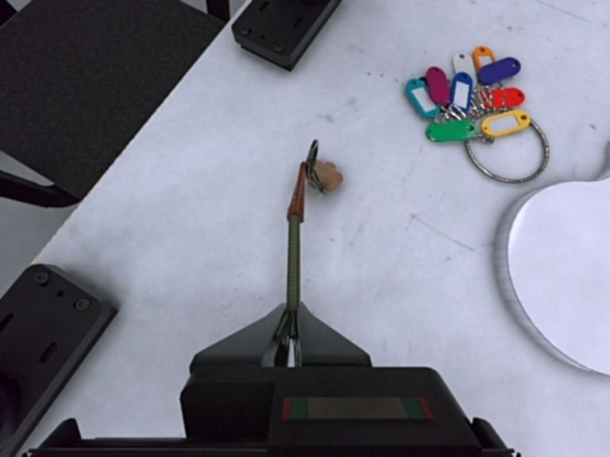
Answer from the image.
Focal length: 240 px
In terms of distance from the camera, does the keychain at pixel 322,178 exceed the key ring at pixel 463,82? No
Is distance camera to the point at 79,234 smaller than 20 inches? Yes
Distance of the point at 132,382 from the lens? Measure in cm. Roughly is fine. About 19 centimetres.
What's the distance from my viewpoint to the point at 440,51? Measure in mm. Somewhere near 274 millimetres.
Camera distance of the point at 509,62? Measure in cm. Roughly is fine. Roughly 26 centimetres from the viewpoint.
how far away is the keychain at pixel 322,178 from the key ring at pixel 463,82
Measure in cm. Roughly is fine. Straight line: 19 centimetres.
